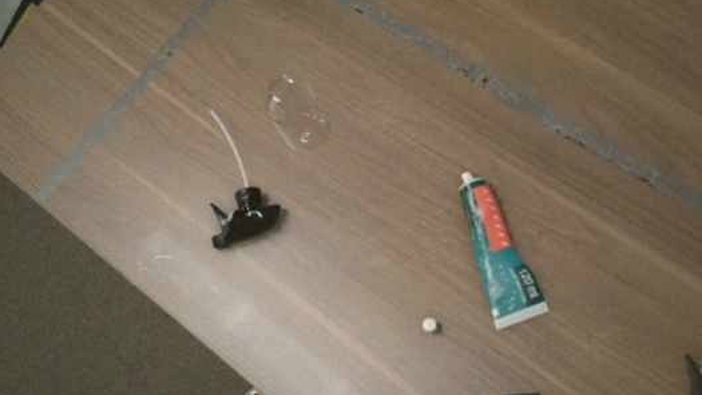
### Is the clear dispenser bottle seen at <286, 106> out past 2000 mm from the camera?
No

### Camera-to-spot at <59, 169> range (mm)? Reply in plain English.
Seen from the camera, the spot at <59, 169> lies at a depth of 1060 mm.

### What's the camera's distance to the spot at <22, 200> (mm)? Reply in plain English.
In this image, the depth of the spot at <22, 200> is roughly 2052 mm.

### Does the spot at <440, 135> lie beyond 800 mm of the camera?
Yes

### How much is the distance from the spot at <59, 169> to the clear dispenser bottle seen at <286, 106> (mm)? Reply in plain English.
The distance of the spot at <59, 169> from the clear dispenser bottle seen at <286, 106> is about 360 mm.

### What's the camera depth reading for the spot at <142, 237> (mm)? Reply in plain English.
The spot at <142, 237> has a depth from the camera of 1007 mm.

### What's the distance from my viewpoint to the spot at <252, 253> (mm)? Reply in plain English.
Looking through the camera, the spot at <252, 253> is about 973 mm away.

### Checking: how far is the spot at <107, 230> from the spot at <440, 135> (mm)? Reply in plain English.
Between the spot at <107, 230> and the spot at <440, 135>, the distance is 437 mm.

